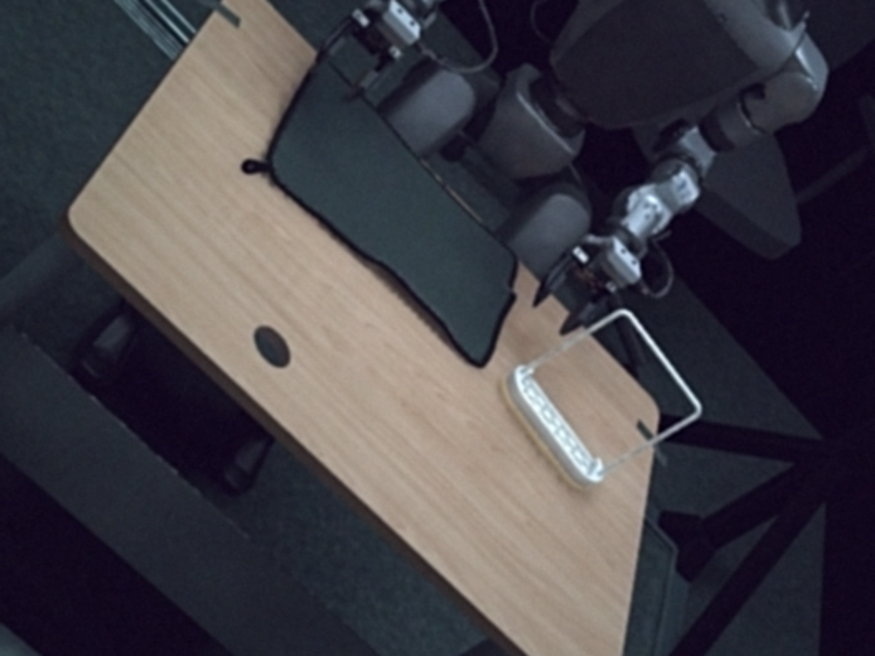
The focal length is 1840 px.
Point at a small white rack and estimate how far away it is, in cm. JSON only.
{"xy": [534, 401], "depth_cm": 219.7}
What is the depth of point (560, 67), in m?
2.351
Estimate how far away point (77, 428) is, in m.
2.068
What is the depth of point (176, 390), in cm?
272.1
